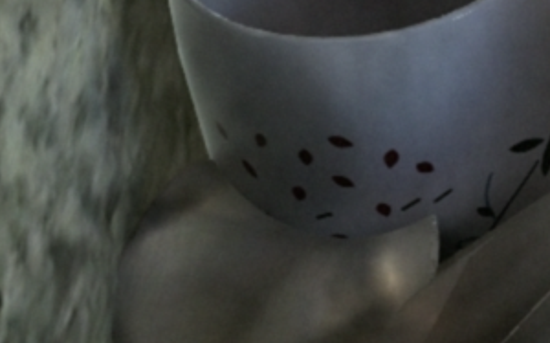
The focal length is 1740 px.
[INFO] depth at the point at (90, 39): 389 mm.
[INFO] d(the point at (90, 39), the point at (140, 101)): 36 mm.
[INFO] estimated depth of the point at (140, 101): 422 mm.
